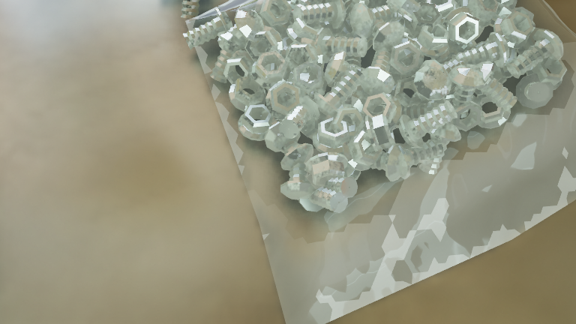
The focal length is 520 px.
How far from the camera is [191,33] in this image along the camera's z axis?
155 millimetres

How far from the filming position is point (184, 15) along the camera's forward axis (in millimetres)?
160

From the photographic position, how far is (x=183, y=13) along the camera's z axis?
0.160 metres

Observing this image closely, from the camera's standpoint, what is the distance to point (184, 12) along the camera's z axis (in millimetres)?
160

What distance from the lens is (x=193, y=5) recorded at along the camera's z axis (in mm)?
159

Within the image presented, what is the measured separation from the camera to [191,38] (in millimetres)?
155

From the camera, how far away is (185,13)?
0.160 meters
